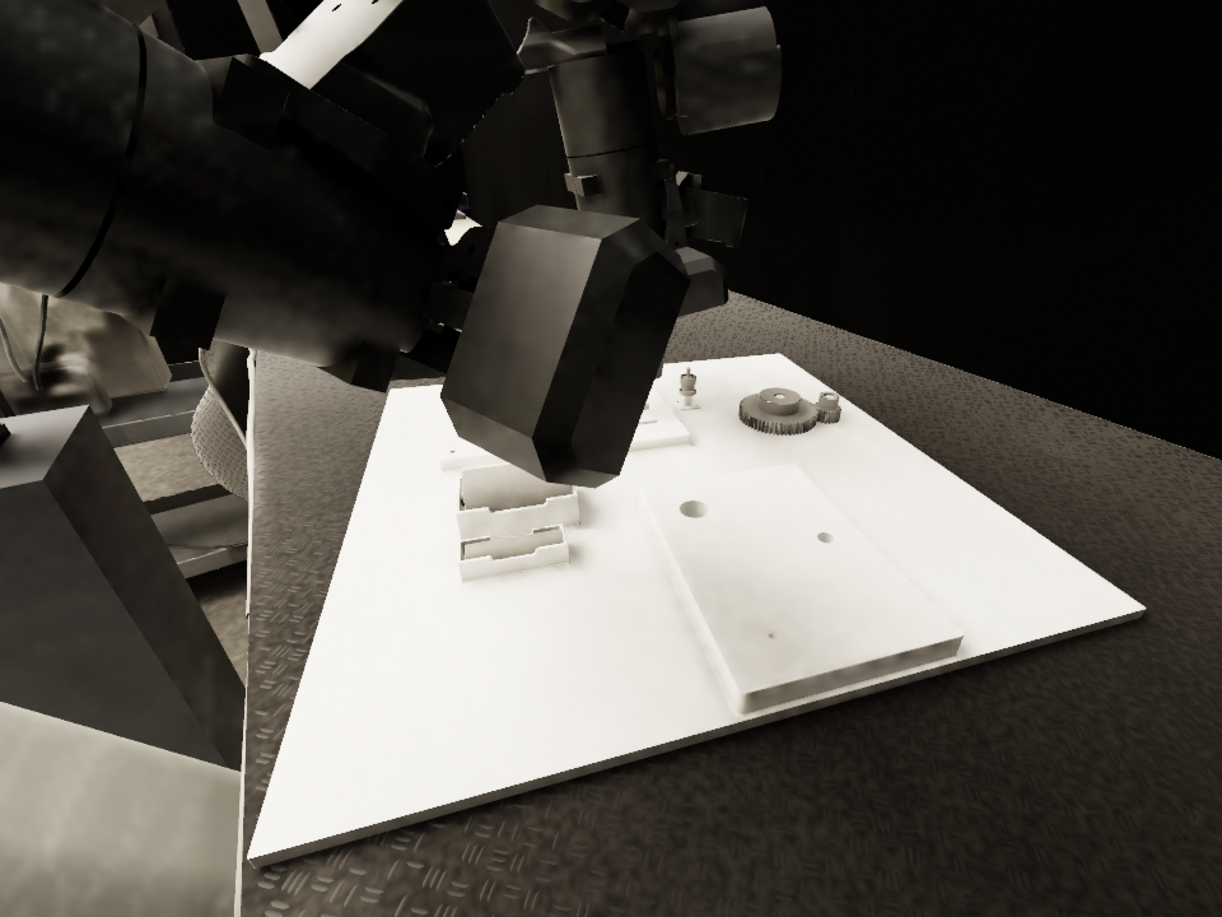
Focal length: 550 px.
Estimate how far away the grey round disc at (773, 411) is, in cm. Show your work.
Real span ≈ 6.4 cm
Opposite edges: (738, 411), (818, 411)
Apparent span = 818 - 738 = 80 px
Distance = focal length × real span / apparent span = 550 × 6.4 / 80 = 44.0 cm
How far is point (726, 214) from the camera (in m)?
0.367
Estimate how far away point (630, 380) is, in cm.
12.7
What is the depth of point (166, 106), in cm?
10.1
